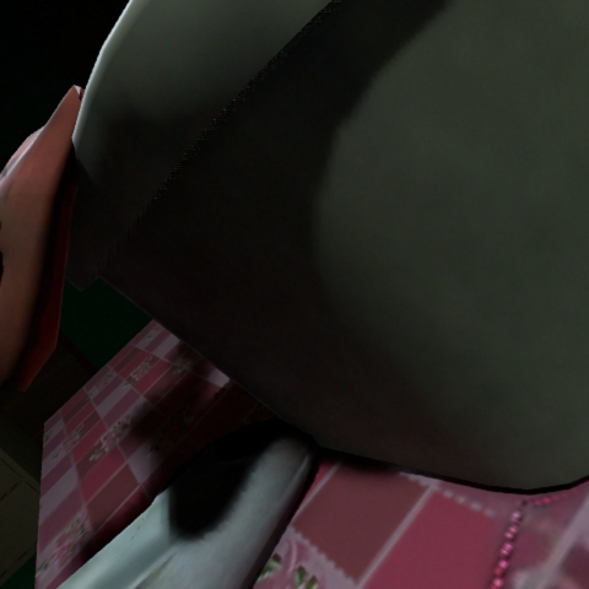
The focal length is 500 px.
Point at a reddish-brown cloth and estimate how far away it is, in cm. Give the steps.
Pixel: (33, 247)
Edge pixels: (1, 391), (37, 130)
Size in the image = sqrt((37 - 1)**2 + (391 - 130)**2) = 263 px
Actual size ~ 11.4 cm
Distance = focal length * actual size / size in the image = 500 * 11.4 / 263 = 21.7 cm
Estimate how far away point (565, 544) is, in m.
0.229
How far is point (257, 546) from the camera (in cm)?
33.7
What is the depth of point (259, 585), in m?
0.336
